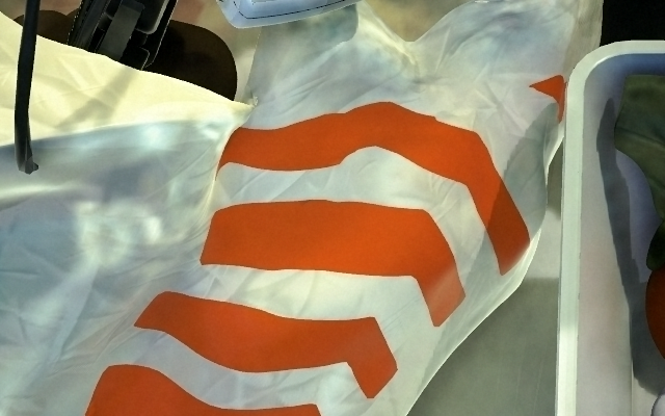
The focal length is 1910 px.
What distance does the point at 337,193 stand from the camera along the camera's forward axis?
742 mm

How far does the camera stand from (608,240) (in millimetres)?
798

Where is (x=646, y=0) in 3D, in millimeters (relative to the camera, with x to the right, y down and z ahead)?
(155, -102, 940)

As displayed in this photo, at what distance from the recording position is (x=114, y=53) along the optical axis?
0.73 meters

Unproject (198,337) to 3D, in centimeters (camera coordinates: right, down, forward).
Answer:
(-5.2, 5.0, 73.9)

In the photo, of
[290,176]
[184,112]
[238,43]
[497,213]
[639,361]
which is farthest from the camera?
[238,43]

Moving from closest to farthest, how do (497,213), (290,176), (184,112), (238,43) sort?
(184,112) < (290,176) < (497,213) < (238,43)

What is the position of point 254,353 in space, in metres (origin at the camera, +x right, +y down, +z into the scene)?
(-0.030, 0.056, 0.739)

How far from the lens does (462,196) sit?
776mm

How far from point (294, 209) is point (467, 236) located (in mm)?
87

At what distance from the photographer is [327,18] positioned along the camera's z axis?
691mm

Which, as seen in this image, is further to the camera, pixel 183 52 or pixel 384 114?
pixel 183 52

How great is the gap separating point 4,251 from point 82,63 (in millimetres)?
84

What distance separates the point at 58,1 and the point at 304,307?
253 millimetres

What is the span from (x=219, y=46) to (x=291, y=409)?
0.17 m

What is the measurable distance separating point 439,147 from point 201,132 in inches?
5.48

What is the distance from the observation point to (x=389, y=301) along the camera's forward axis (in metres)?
0.76

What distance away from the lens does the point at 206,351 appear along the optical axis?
0.74 meters

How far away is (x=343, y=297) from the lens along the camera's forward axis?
2.454 feet

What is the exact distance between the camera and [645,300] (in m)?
0.85

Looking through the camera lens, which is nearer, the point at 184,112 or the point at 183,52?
the point at 184,112

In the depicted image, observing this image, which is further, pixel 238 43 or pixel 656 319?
pixel 238 43

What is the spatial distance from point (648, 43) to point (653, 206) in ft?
0.32
